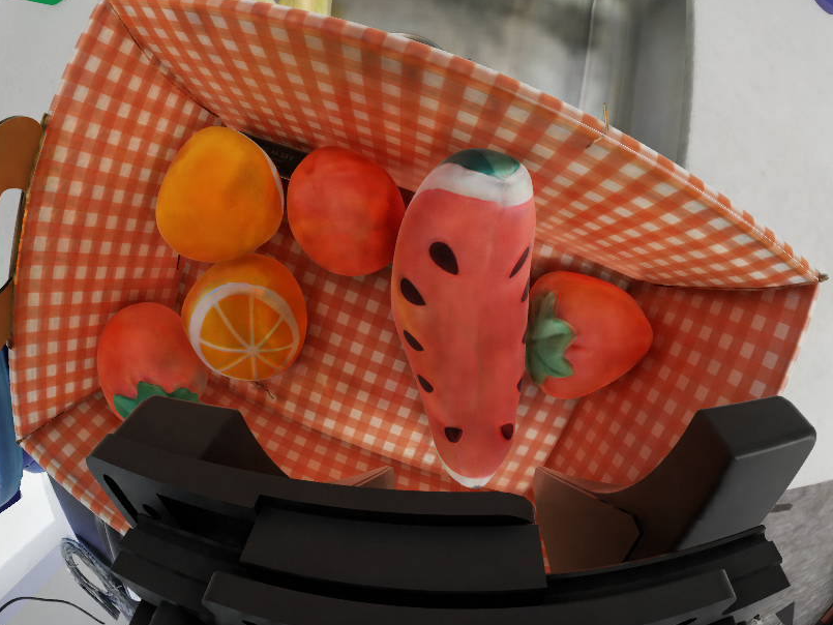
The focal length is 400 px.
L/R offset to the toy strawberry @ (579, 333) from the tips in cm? Right: 4.2 cm
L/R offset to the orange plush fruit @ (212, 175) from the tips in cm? Left: 8.9 cm
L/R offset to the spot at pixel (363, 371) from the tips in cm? Left: 4.7 cm
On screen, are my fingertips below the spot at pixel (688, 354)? Yes
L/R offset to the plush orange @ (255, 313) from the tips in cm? Left: 7.6 cm
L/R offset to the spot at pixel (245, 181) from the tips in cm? Left: 7.8 cm
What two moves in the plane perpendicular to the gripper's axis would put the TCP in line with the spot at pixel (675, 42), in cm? Right: 14.9 cm, then up: 20.2 cm
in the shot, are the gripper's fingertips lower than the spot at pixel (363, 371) Yes
